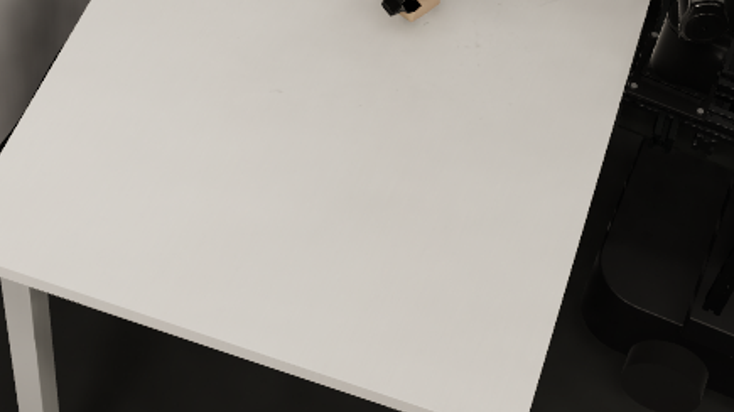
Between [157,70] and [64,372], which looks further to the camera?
[64,372]

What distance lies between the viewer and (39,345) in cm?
198.2

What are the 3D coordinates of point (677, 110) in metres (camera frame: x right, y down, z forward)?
(0.413, -0.127, 2.015)

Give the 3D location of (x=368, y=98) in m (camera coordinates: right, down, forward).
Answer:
(0.002, -0.140, 1.980)

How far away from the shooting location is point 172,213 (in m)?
1.838

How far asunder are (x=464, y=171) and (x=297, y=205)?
0.728ft

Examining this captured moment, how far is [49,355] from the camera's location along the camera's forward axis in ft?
6.692

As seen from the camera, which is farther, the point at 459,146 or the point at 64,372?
the point at 64,372

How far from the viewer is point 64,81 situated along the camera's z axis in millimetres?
1938

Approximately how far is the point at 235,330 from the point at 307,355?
8.9 centimetres

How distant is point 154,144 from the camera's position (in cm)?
189.6

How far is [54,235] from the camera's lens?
180.1cm

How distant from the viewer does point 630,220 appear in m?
2.615

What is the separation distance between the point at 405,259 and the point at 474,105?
268 millimetres

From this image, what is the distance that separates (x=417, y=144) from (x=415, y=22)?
0.692 feet

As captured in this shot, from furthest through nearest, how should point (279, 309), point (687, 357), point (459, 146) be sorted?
point (687, 357), point (459, 146), point (279, 309)

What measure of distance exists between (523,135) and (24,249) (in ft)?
2.125

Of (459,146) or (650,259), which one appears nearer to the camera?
(459,146)

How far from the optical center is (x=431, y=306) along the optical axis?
180.3 cm

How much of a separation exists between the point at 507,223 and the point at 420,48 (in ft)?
0.981

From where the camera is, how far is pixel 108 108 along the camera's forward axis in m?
1.921

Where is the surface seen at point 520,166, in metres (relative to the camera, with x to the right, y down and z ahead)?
(0.197, -0.051, 1.943)

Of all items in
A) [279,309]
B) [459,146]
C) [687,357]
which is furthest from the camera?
[687,357]
